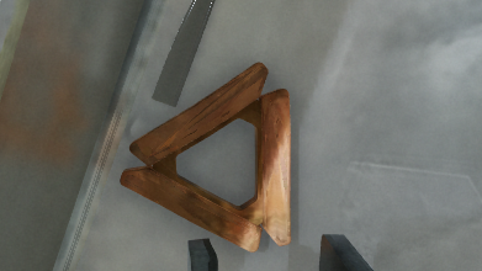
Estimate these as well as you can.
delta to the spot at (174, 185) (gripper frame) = Left by 2.7cm, up by 0.2cm and forward by 8.2cm.
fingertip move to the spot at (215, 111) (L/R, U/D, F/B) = Left by 0.8cm, up by 3.6cm and forward by 8.6cm.
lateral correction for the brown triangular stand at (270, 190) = Right by 1.8cm.
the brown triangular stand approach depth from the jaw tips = 8.0cm.
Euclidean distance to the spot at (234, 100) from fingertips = 9.5cm.
